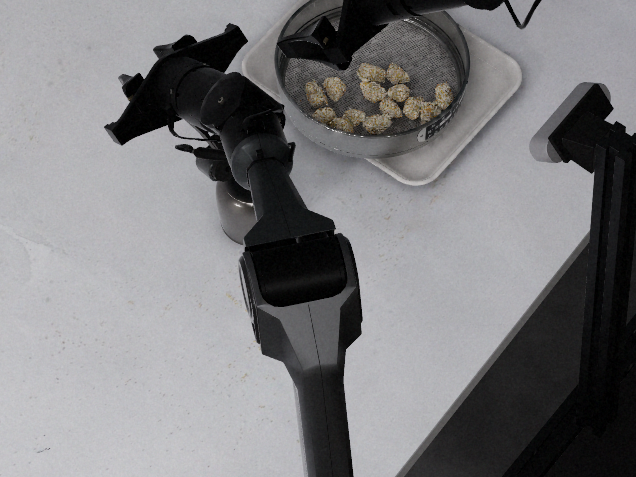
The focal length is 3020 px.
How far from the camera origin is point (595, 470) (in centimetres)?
298.3

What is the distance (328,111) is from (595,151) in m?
0.60

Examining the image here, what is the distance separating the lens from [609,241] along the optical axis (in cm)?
268.5

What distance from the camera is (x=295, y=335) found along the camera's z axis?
8.488 ft

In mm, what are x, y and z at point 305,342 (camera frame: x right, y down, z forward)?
(-11, 89, 2589)

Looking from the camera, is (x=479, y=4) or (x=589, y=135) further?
(x=479, y=4)

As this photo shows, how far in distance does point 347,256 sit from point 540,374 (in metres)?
1.31

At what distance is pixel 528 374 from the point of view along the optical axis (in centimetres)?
387.5

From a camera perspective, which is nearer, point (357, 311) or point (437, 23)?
point (357, 311)

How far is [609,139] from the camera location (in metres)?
2.57

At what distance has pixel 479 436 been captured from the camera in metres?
3.83

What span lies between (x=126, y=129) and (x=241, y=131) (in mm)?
220

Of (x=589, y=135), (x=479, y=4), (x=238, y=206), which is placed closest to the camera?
(x=589, y=135)

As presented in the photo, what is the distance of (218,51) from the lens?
295.2cm

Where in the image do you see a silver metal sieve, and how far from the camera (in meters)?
(397, 143), 3.120 meters

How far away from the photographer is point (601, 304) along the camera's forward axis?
2.80m

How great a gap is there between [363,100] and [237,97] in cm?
42.0

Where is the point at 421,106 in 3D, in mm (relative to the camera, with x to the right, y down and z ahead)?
(108, -138, 3156)
